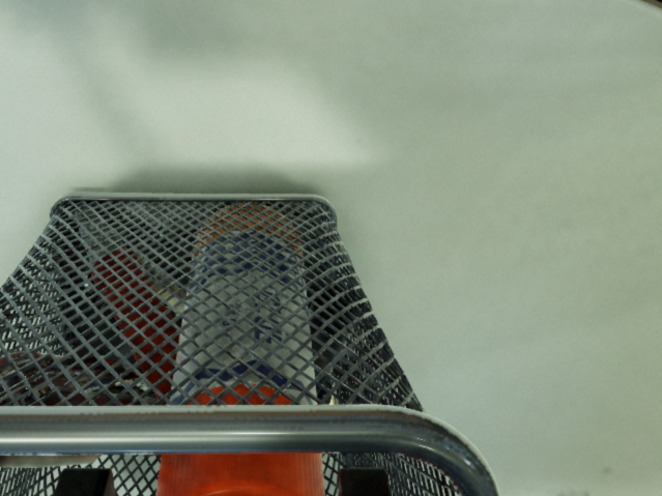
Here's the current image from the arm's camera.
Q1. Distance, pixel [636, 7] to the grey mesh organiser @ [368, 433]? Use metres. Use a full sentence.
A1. Measured in 3D, the distance from pixel [636, 7] to the grey mesh organiser @ [368, 433] is 0.136 m.

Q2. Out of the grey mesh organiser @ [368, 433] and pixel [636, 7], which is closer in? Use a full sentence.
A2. Looking at the grey mesh organiser @ [368, 433] and pixel [636, 7], what sits nearer the lens is the grey mesh organiser @ [368, 433].

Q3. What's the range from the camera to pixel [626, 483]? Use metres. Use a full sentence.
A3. As far as I can tell, pixel [626, 483] is 0.275 m from the camera.

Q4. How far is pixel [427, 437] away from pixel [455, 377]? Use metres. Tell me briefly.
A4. Between pixel [427, 437] and pixel [455, 377], the distance is 0.134 m.

